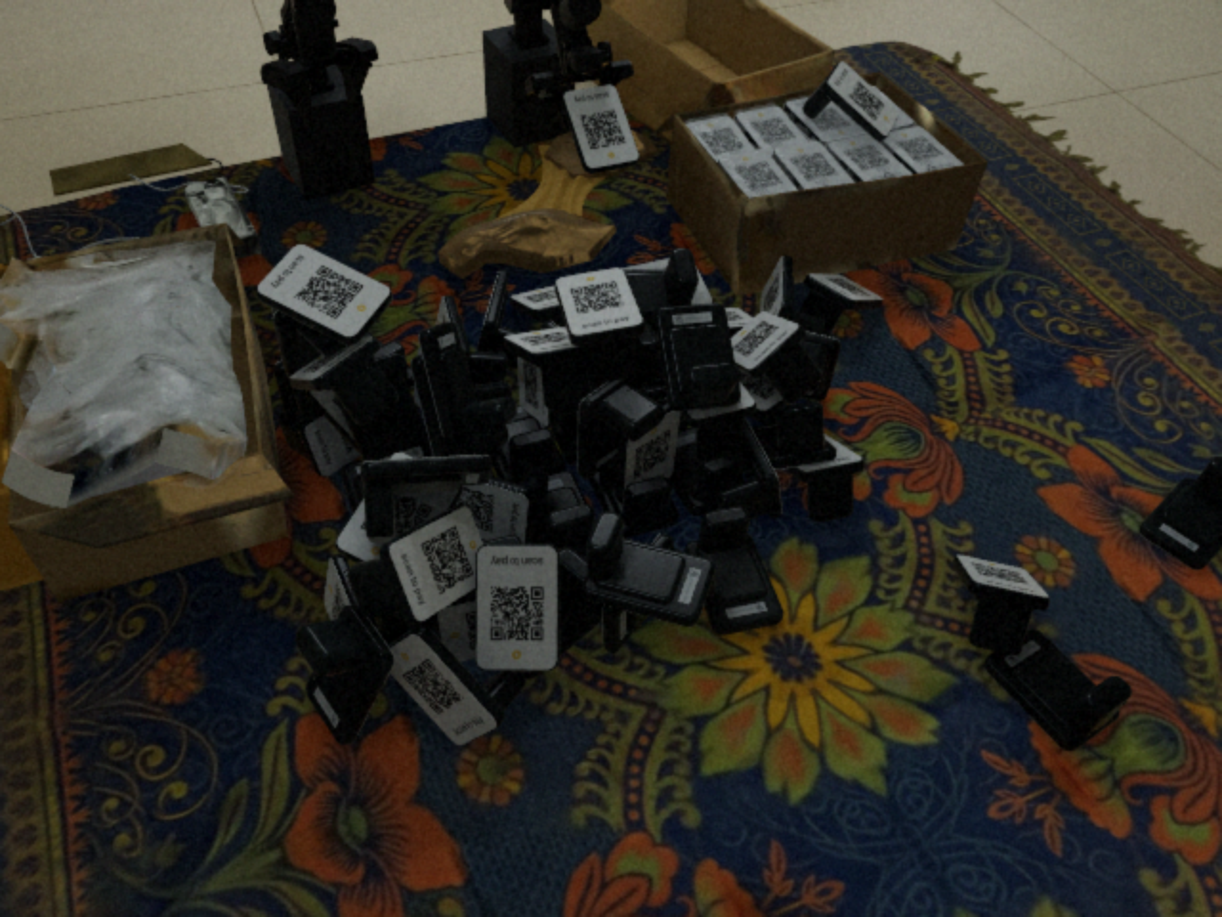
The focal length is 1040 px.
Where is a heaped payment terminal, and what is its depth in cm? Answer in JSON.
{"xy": [743, 577], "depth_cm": 142.5}
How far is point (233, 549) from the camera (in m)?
1.442
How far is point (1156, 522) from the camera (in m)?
1.536
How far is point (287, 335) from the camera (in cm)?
137.0
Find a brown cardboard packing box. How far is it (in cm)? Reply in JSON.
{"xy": [858, 230], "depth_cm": 186.0}
